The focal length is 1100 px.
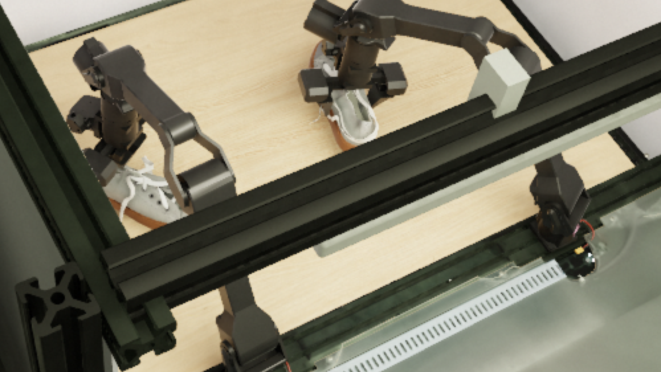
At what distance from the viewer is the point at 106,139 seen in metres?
1.74

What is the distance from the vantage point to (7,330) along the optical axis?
142.4cm

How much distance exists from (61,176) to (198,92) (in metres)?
1.29

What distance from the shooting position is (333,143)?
6.570 ft

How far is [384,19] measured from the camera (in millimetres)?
1736

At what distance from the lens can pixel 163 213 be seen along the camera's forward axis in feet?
5.98

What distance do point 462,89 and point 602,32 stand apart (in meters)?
0.29

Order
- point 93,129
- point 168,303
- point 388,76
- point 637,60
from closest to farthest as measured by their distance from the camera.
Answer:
point 168,303
point 637,60
point 93,129
point 388,76

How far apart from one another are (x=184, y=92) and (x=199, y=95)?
28 millimetres

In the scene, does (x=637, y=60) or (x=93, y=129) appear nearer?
(x=637, y=60)

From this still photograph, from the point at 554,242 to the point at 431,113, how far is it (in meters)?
0.34

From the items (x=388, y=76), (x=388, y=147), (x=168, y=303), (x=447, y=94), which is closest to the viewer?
(x=168, y=303)

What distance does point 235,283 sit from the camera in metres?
1.57

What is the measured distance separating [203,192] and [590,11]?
1.00 meters

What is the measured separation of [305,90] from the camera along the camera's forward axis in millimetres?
1869

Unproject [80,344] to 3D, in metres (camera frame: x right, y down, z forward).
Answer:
(-0.161, 0.102, 0.700)

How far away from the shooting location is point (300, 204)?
73.8 centimetres

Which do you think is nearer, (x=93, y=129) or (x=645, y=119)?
(x=93, y=129)

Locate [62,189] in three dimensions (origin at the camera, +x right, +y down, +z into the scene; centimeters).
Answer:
(-18.3, 0.3, 74.5)

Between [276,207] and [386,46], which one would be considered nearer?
[276,207]

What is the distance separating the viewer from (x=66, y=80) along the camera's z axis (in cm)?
199.7

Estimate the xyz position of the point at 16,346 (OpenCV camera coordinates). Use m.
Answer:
(-0.400, 0.204, 1.387)

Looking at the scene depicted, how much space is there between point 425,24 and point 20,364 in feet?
2.59
